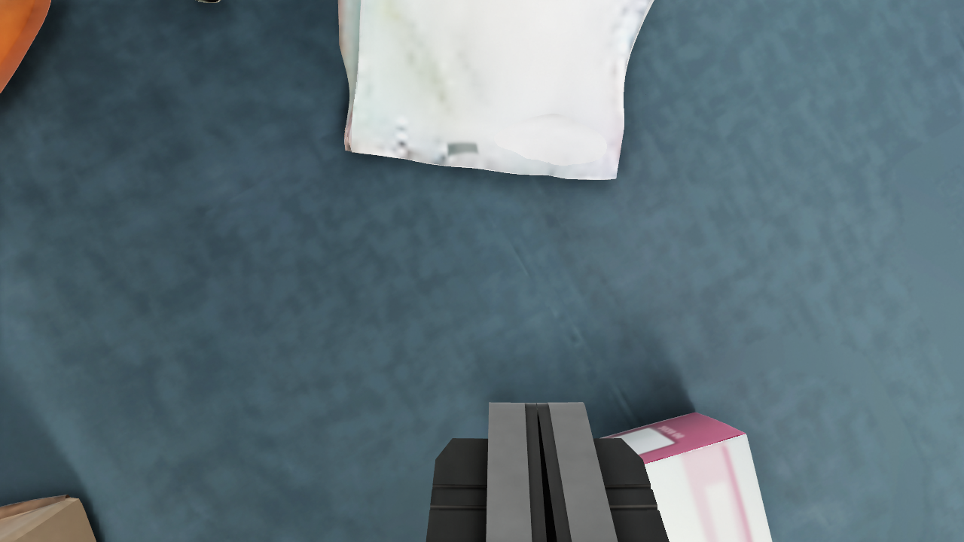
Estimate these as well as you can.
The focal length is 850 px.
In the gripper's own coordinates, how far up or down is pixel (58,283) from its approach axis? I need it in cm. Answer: 3.1 down
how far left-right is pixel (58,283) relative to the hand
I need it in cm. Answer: 13.8 to the left
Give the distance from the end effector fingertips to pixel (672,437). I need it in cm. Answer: 14.0
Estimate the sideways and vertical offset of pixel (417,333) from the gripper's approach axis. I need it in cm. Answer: 2.8 to the left, 4.9 down
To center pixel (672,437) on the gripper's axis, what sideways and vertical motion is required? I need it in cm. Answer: 4.8 to the right, 6.8 down
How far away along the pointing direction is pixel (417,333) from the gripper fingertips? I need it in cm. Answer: 14.3
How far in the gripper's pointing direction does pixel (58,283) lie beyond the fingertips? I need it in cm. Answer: 14.2
